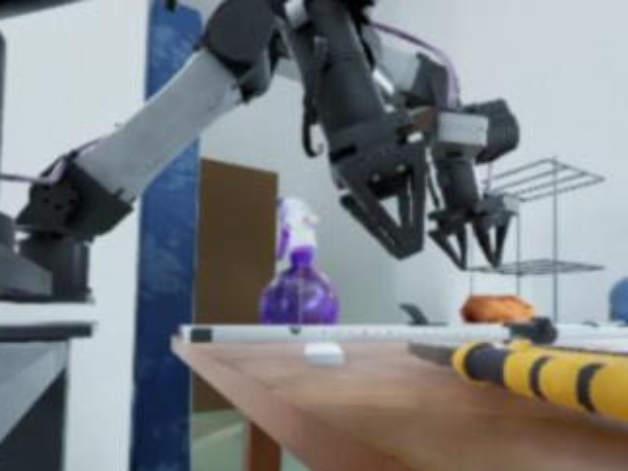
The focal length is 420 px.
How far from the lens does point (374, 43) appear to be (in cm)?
43.8

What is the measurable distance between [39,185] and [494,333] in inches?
19.51

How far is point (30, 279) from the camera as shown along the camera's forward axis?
0.167 metres

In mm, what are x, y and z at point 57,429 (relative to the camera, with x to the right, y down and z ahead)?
(-261, 212, 503)

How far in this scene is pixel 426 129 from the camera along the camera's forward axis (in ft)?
1.256

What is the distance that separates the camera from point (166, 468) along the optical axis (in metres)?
1.403

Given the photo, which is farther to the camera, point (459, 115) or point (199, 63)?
point (199, 63)

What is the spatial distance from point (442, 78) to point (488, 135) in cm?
9.7

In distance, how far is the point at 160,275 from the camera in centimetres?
150.0

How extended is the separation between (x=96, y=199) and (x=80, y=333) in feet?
0.503

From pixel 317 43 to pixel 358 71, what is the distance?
4.0 centimetres

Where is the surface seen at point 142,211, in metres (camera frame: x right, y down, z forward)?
(-0.497, -0.057, 1.524)

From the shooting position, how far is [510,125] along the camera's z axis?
1.888ft

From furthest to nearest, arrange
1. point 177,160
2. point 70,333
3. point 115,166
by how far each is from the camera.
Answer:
point 177,160
point 115,166
point 70,333

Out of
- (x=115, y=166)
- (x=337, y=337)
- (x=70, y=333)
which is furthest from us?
(x=115, y=166)

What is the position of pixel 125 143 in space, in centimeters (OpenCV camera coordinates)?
(-19.6, -9.6, 56.1)

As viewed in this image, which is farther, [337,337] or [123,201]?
[123,201]

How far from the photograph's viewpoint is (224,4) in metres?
0.596

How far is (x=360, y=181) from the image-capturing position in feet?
1.028

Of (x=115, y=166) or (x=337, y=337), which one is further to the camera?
(x=115, y=166)

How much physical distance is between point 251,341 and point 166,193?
51.86 inches

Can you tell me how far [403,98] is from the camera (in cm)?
59.6

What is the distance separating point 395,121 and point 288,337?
175 millimetres
